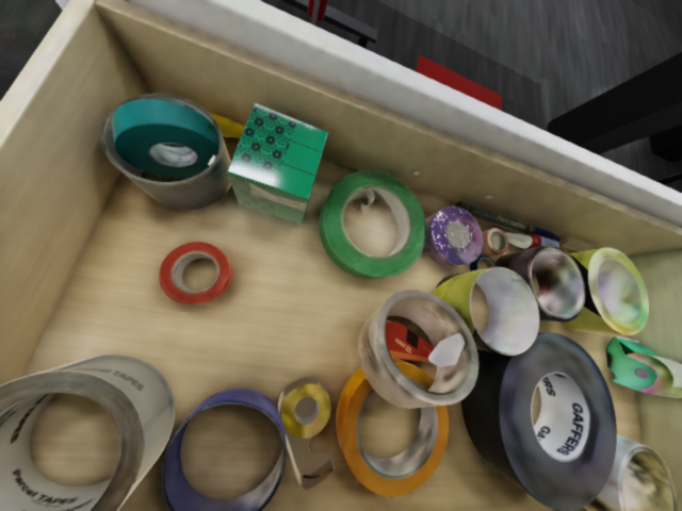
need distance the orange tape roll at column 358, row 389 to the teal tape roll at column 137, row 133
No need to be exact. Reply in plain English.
roughly 26 cm
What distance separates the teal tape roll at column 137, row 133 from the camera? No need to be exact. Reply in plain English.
Roughly 16 cm.
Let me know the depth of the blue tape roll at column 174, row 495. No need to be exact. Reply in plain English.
Roughly 16 cm from the viewpoint.
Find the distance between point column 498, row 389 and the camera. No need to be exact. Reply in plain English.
Somewhere near 22 cm.
